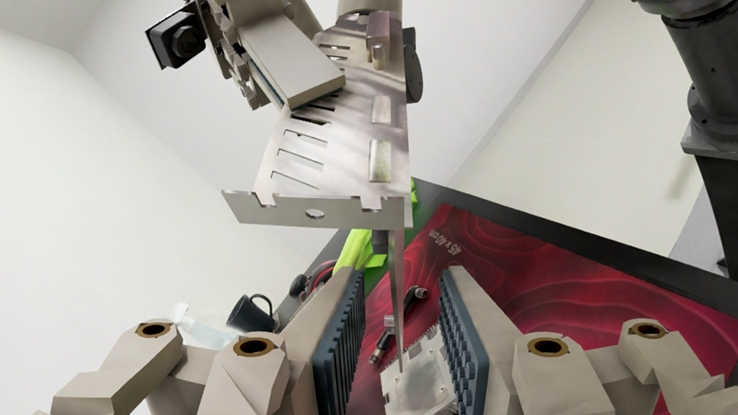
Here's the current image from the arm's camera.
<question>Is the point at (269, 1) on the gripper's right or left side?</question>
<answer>left</answer>
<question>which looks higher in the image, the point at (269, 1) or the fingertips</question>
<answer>the point at (269, 1)</answer>
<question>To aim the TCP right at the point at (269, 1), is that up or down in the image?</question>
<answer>up</answer>
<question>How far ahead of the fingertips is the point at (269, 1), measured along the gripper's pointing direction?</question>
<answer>around 30 millimetres</answer>
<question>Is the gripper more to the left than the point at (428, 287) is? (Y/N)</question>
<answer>Y</answer>
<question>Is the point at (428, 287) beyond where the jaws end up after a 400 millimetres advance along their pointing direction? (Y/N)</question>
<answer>N</answer>
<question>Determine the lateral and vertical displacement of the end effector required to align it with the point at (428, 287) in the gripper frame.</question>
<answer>right 31 millimetres and down 102 millimetres</answer>
